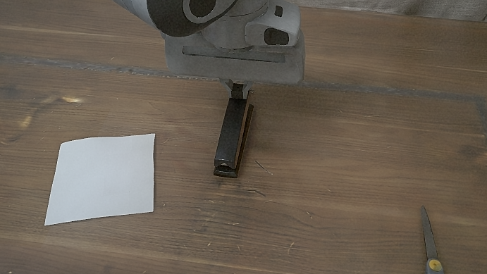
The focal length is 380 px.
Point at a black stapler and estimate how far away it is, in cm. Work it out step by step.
Position in the image: (227, 144)
Edges: (223, 177), (242, 98)
Apparent span = √((242 - 223)² + (177 - 98)²) = 81 px
True span ≈ 12.9 cm
Distance from the camera = focal length · true span / apparent span = 380 · 12.9 / 81 = 60.5 cm
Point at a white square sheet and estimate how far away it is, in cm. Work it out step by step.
Position in the image: (89, 177)
Edges: (52, 182), (153, 176)
Apparent span = √((153 - 52)² + (182 - 176)²) = 101 px
True span ≈ 14.8 cm
Distance from the camera = focal length · true span / apparent span = 380 · 14.8 / 101 = 55.7 cm
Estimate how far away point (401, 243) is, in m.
0.52
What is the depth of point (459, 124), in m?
0.65
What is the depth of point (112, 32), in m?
0.78
